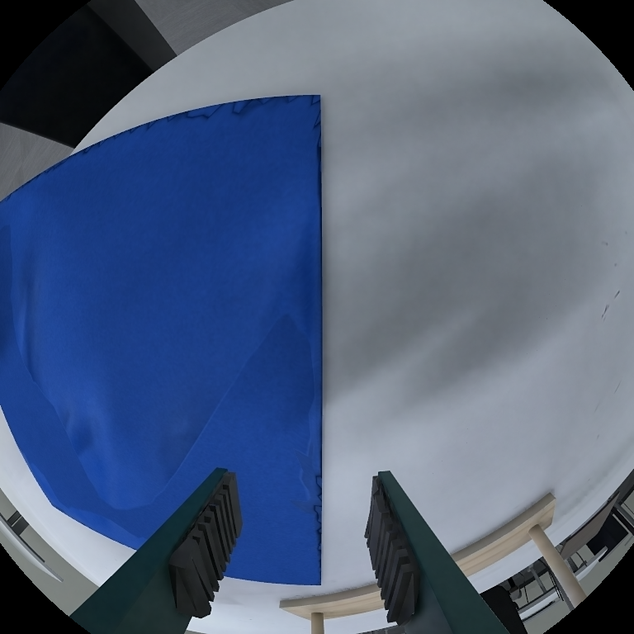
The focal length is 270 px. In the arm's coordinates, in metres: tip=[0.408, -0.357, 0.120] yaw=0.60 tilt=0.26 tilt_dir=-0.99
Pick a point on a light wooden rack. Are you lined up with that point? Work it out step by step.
Light wooden rack: pixel (537, 517)
Going straight down, the gripper lands at: (308, 413)
Gap right in the image ≈ 0.231 m
Gap up in the image ≈ -0.156 m
Image right, in the arm's axes = (cos(yaw), sin(yaw)) = (cos(0.60), sin(0.60)) = (0.825, 0.565)
Image up, in the arm's axes = (-sin(yaw), cos(yaw)) = (-0.565, 0.825)
Move = gap right × image right + gap up × image up = 0.231 × (0.825, 0.565) + (-0.156) × (-0.565, 0.825) = (0.279, 0.002) m
New position = tip + move = (0.408, -0.357) + (0.279, 0.002) = (0.687, -0.355) m
Distance to move = √(0.279² + 0.002²) = 0.279 m
Lined up (within 0.02 m)? 0.279 ≥ 0.02, so no
